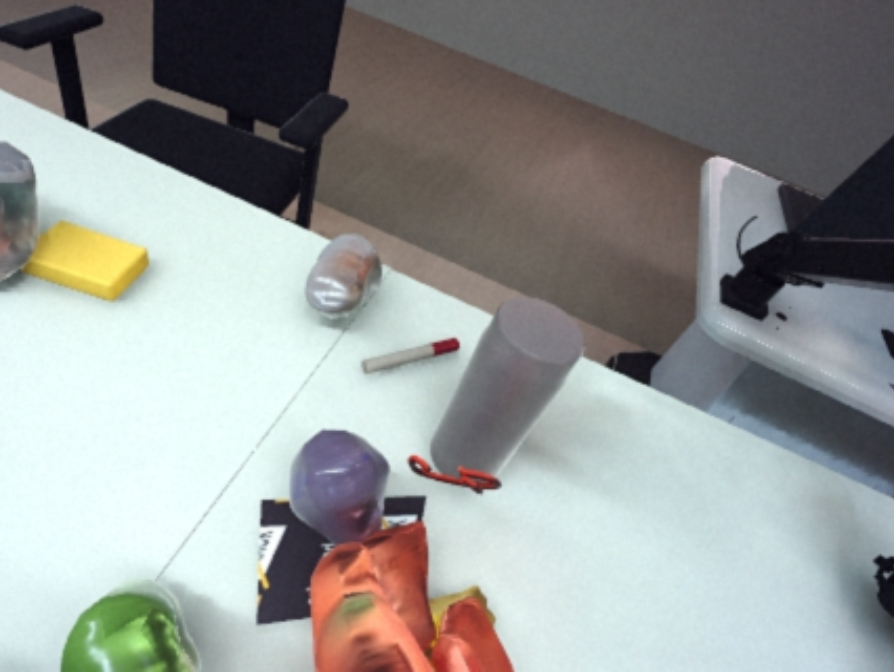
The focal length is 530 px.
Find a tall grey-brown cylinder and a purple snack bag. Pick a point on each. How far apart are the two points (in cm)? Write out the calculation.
Tall grey-brown cylinder: at (506, 360), depth ≈ 38.3 cm
Purple snack bag: at (330, 502), depth ≈ 35.4 cm
Offset in the image plane ≈ 15.5 cm
Depth offset = 38.3 − 35.4 = 2.9 cm
Total distance = √(offset in the image plane² + depth offset²) = √(15.5² + 2.9²) = 15.8 cm
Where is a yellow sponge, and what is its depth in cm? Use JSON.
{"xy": [53, 257], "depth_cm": 53.5}
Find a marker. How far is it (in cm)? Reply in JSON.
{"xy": [397, 360], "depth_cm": 56.6}
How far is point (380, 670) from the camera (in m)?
0.259
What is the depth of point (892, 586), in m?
0.459
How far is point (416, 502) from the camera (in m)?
0.467
